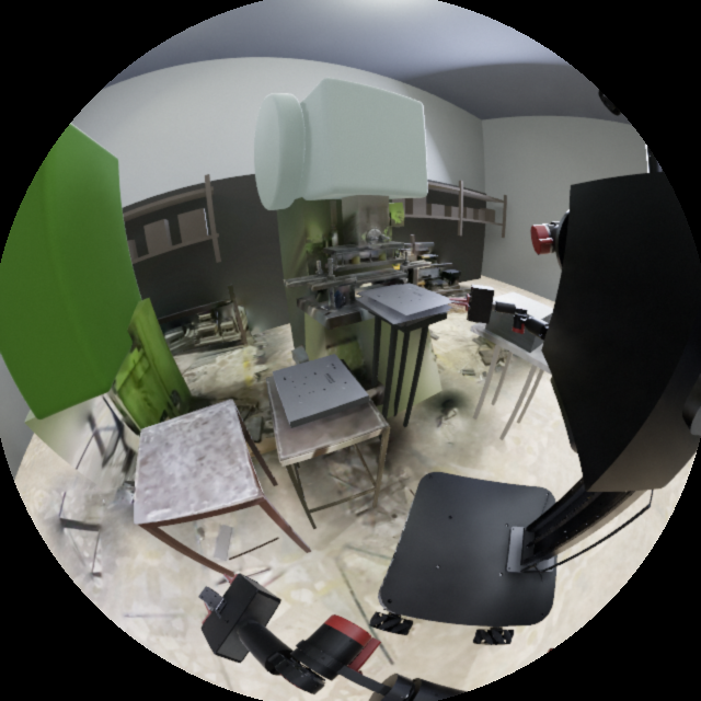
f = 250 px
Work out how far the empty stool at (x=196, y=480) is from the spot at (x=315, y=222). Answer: Around 1150 millimetres.
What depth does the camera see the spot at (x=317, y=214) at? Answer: Around 1070 millimetres.
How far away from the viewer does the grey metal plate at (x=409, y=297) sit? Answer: Around 943 millimetres.
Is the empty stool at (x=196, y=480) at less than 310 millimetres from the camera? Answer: No.
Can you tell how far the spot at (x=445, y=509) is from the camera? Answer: Around 696 millimetres.
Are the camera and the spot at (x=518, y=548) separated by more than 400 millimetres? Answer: Yes.
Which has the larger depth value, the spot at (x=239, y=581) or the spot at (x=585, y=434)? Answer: The spot at (x=239, y=581).
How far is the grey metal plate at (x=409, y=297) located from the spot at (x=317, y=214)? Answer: Around 609 millimetres.
